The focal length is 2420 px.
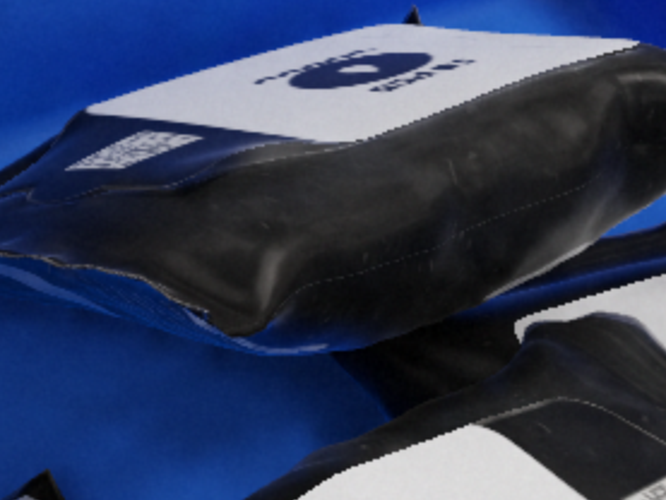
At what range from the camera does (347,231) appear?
30.3cm

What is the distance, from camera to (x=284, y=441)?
35.9 cm

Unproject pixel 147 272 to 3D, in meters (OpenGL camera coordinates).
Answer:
(-0.022, -0.003, -0.294)

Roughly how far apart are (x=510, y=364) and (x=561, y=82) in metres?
0.041

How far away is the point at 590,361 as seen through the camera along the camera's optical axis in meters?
0.342

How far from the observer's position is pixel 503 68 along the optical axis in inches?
13.66

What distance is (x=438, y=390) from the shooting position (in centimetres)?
34.9

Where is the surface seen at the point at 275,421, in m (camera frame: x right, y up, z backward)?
(-0.009, -0.026, -0.361)

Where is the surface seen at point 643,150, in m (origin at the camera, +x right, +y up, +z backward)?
(0.046, 0.015, -0.354)

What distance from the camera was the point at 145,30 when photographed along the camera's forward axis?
391mm

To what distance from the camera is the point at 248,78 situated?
36.2 cm

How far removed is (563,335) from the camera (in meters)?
0.349

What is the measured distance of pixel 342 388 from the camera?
370mm
